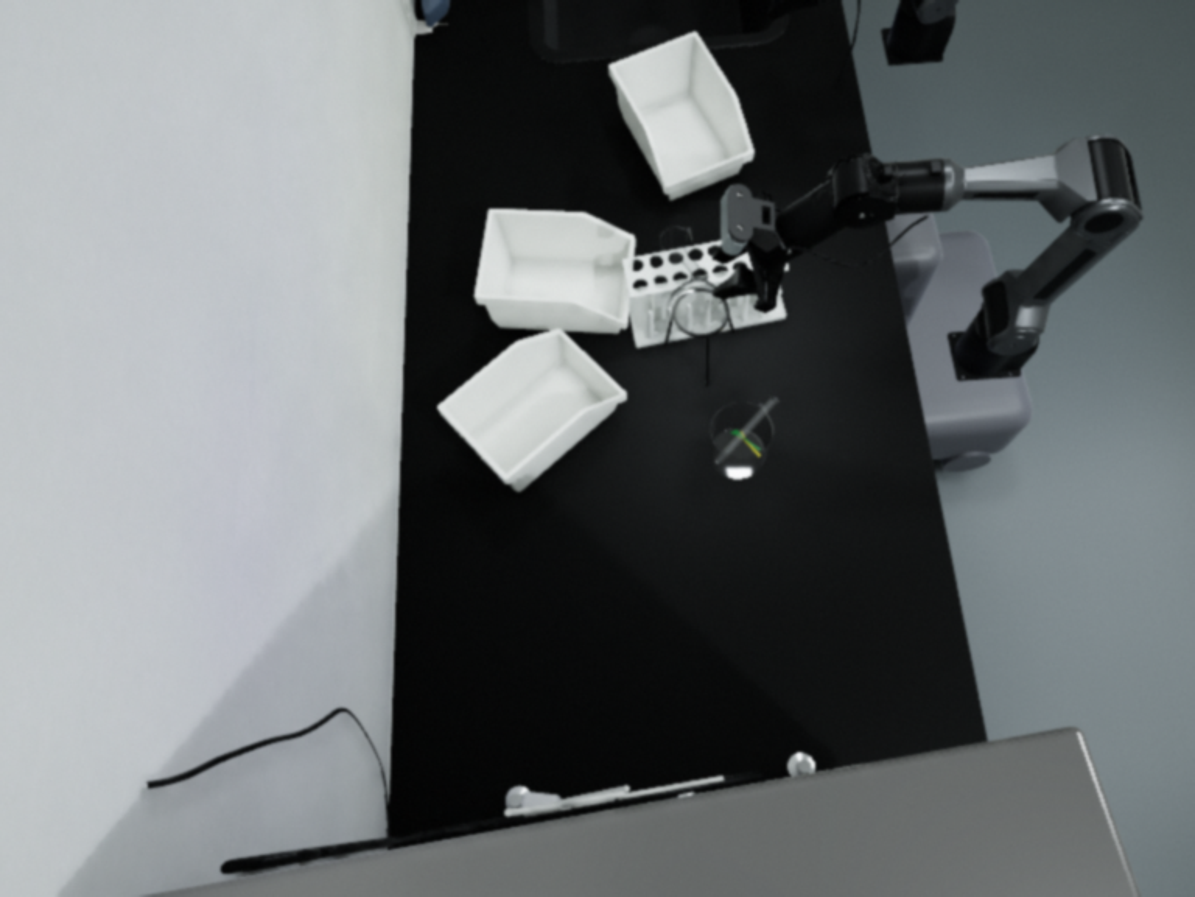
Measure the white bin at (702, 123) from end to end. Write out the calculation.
Physical span ≈ 23.6 cm
Edges: (656, 46), (711, 183)
Apparent span = √((711 - 656)² + (183 - 46)²) = 148 px
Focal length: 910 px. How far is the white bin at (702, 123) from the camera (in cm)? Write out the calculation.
Depth = focal length × physical span / apparent span = 910 × 23.6 / 148 = 145.1 cm
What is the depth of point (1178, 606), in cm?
189.7
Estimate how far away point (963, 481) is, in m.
2.027
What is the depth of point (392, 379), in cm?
136.5
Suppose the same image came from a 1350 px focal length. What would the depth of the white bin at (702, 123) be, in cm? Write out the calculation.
Depth = focal length × physical span / apparent span = 1350 × 23.6 / 148 = 215.3 cm
